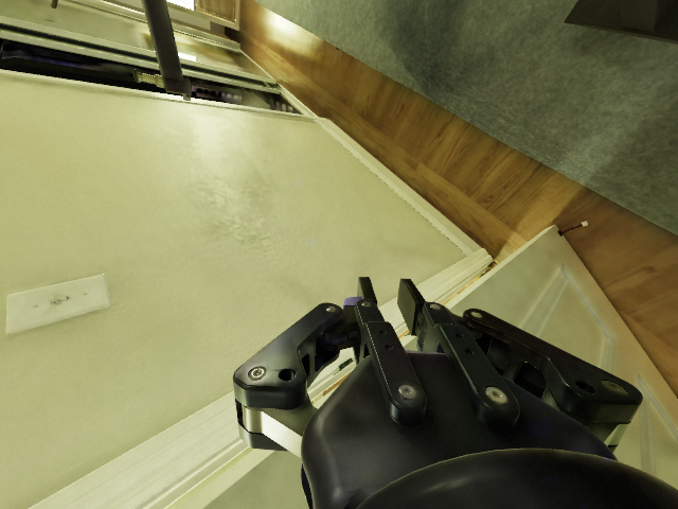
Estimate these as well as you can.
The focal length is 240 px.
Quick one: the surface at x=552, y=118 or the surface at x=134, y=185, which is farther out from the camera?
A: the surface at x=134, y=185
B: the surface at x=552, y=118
B

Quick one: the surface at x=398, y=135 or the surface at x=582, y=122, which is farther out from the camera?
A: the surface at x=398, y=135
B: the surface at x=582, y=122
A

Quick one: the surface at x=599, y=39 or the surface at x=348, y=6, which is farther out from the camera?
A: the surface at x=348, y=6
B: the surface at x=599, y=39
A

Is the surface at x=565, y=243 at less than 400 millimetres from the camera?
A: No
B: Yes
A

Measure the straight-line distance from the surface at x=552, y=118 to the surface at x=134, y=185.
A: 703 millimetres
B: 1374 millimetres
B

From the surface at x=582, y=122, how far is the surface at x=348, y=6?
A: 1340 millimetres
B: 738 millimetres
A

